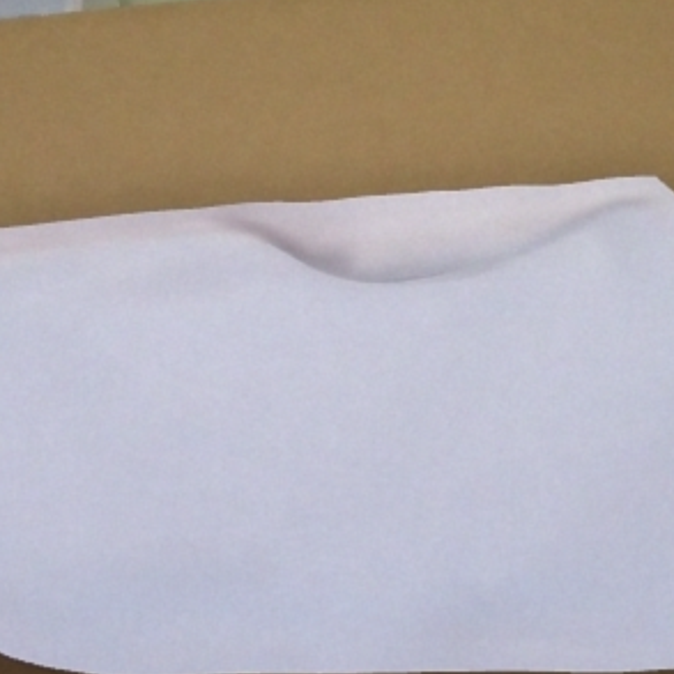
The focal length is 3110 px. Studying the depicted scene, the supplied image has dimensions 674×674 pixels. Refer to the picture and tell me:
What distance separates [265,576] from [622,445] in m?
0.045

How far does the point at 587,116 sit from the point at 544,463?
0.236ft

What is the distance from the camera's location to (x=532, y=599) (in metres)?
0.355

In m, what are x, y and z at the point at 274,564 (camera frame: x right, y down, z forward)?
(-0.007, 0.026, 0.361)

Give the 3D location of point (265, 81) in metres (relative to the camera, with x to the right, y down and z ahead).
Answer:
(-0.010, -0.035, 0.430)

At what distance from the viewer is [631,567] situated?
0.357 meters

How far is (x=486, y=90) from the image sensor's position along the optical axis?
426 mm

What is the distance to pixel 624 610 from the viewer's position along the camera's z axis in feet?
1.157

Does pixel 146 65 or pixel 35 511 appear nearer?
pixel 35 511

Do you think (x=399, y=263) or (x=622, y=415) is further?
(x=399, y=263)

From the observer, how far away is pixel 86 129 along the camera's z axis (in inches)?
16.85

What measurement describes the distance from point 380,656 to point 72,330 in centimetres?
6.5

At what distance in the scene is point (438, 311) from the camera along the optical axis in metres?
0.387

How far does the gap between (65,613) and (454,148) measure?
99 mm

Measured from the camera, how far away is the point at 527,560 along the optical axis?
359 mm

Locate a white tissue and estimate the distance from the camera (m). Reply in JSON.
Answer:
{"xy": [31, 608], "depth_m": 0.357}

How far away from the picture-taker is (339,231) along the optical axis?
1.346 ft
